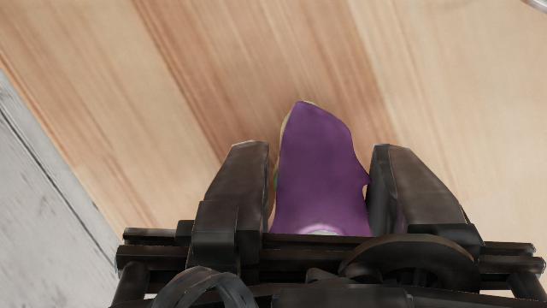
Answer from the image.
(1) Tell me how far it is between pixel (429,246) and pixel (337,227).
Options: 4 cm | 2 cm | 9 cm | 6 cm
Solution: 6 cm
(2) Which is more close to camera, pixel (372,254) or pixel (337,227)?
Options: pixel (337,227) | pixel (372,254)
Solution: pixel (372,254)
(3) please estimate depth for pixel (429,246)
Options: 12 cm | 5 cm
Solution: 12 cm
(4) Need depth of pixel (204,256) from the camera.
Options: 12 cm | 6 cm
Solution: 12 cm
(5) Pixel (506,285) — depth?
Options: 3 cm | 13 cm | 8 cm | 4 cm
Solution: 13 cm
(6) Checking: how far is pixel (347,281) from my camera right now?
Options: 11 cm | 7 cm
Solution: 11 cm
